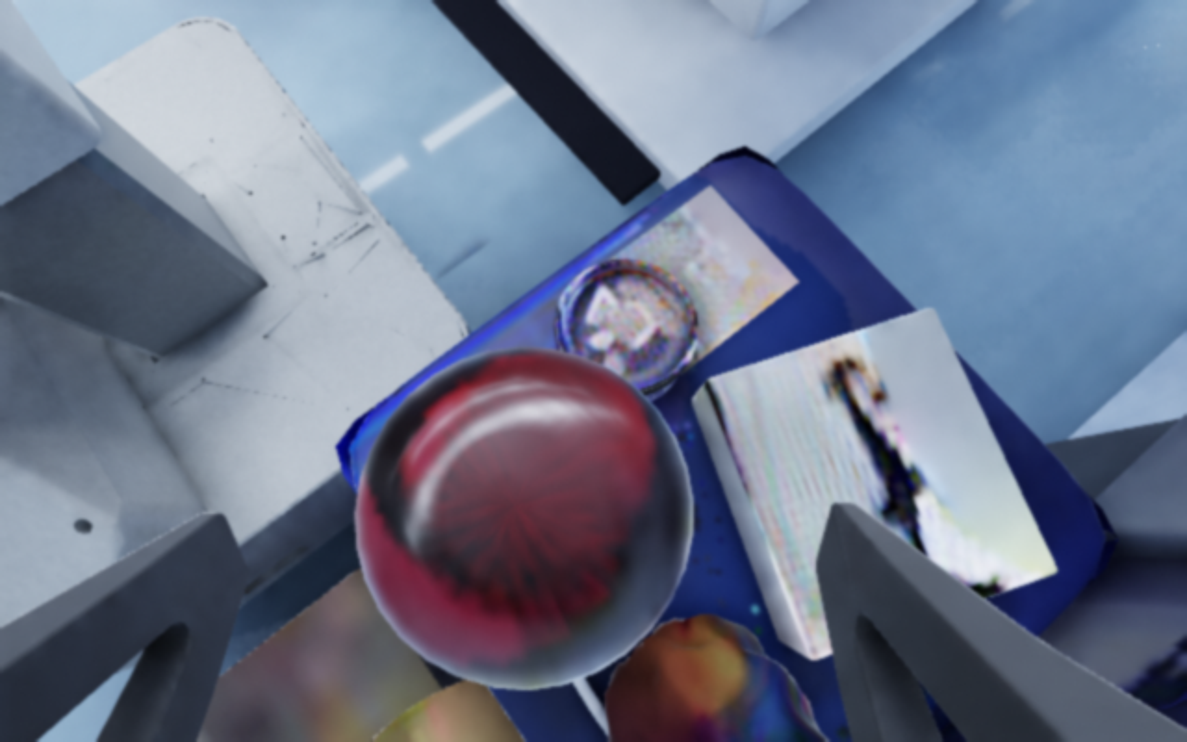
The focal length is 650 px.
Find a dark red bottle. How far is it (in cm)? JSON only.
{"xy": [535, 503], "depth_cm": 11.7}
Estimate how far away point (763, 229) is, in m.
0.35
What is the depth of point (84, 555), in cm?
44.4
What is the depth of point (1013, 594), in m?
0.31
